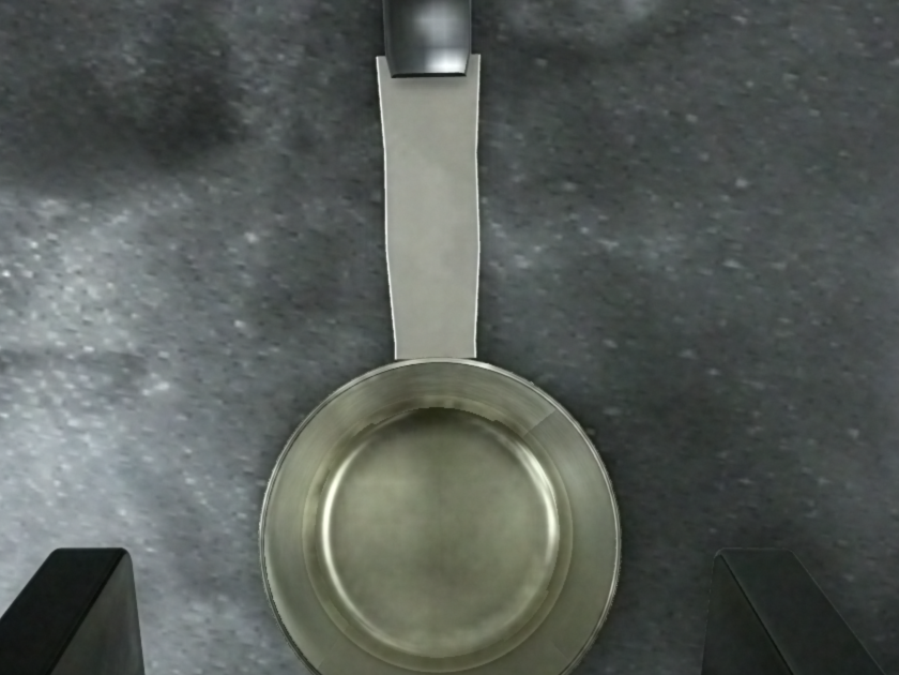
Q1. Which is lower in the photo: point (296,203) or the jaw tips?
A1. the jaw tips

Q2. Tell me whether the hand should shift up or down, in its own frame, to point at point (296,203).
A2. up

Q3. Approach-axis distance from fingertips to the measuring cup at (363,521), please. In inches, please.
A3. approximately 1.3 in

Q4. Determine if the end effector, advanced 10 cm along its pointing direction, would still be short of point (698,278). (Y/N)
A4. N

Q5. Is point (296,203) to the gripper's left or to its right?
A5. left

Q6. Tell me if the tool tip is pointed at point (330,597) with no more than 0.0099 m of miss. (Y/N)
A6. N

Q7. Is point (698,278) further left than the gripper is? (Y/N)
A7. N

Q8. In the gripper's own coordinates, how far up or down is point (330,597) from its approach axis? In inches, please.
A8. down 0.6 in

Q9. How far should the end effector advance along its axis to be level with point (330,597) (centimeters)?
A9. approximately 2.7 cm

